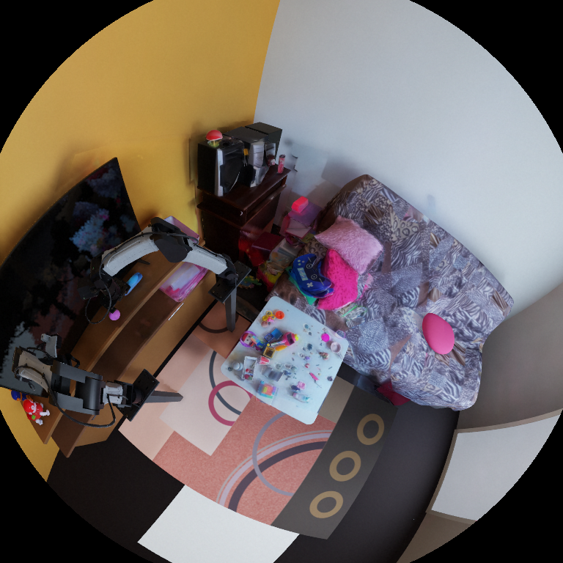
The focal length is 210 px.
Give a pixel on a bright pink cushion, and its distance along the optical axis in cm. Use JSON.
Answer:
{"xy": [333, 263], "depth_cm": 114.1}

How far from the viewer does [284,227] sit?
1535 millimetres

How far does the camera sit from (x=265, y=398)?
36.97 inches

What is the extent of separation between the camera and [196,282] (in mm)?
1017

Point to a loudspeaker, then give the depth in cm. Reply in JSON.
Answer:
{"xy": [220, 172], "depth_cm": 97.9}

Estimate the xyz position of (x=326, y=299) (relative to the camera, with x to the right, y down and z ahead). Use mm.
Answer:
(255, 102, 1185)

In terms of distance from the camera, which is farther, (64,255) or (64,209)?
(64,255)

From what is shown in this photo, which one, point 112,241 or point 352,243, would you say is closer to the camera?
point 112,241

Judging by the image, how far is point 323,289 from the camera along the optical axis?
1.110 metres

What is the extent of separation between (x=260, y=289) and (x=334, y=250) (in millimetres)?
749

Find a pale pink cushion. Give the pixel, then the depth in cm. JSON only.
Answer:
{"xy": [339, 238], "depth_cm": 117.7}

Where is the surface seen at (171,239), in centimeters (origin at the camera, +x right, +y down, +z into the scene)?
(-29.3, -11.3, 51.1)

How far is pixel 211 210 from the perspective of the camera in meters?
1.253

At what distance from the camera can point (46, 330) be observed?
41.1 cm

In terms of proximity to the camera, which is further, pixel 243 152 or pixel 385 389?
pixel 385 389

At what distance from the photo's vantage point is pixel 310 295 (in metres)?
1.139

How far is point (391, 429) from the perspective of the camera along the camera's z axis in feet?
4.184

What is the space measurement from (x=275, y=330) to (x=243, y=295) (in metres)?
0.592

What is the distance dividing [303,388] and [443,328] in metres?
1.152

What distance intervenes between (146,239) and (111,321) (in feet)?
1.725
